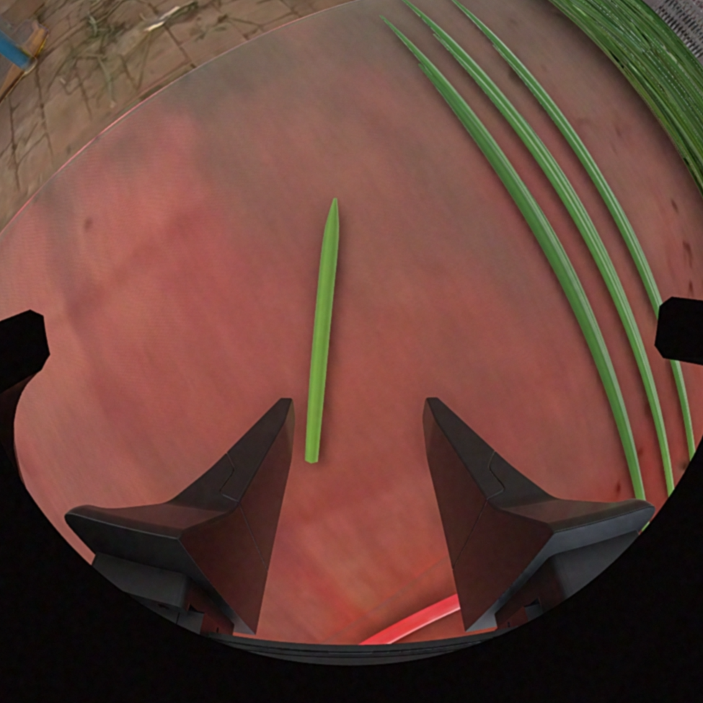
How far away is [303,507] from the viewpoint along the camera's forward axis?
14.8 cm

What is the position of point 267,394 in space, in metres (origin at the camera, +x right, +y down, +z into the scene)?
(-0.035, 0.018, 0.145)

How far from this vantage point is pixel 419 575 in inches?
5.90

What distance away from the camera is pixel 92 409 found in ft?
0.475

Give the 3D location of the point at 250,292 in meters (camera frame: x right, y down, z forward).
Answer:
(-0.042, -0.025, 0.144)

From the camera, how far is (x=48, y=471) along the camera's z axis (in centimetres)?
14.6

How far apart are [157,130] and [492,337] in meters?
0.192

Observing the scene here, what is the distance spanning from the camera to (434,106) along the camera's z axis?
0.140 m

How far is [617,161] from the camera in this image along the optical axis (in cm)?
14.1

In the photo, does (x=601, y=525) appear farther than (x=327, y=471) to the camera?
No

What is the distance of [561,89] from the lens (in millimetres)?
139

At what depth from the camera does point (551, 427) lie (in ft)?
0.483

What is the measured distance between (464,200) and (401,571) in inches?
6.89

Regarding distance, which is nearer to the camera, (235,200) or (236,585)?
(236,585)

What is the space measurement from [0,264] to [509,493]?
0.276 meters

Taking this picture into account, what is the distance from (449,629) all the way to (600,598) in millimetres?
205

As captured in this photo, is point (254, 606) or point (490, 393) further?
point (490, 393)

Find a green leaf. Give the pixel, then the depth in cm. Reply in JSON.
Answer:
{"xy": [314, 430], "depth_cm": 14.3}

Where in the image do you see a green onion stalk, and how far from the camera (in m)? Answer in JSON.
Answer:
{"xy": [495, 153], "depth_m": 0.136}

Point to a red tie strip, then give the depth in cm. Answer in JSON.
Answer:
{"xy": [412, 621], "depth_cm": 14.1}
